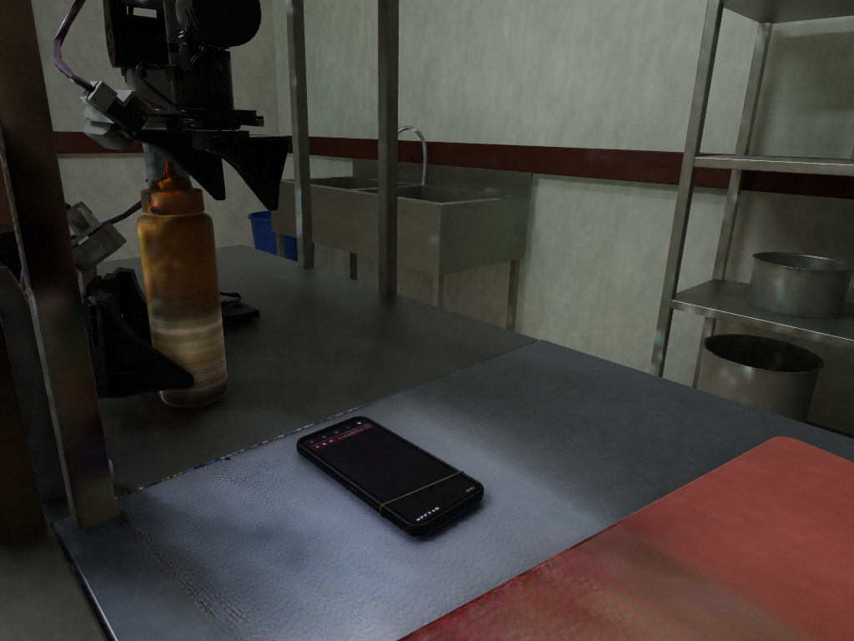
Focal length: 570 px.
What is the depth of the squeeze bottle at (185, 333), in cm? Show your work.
Real size ≈ 19.8 cm
Edges: (174, 215), (192, 407)
Size in the image = √((192 − 174)² + (407 − 215)²) = 193 px
Distance = focal length × real size ÷ size in the image = 570 × 19.8 ÷ 193 = 58.5 cm
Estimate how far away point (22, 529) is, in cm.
38.4
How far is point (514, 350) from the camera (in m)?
0.784
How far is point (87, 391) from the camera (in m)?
0.398
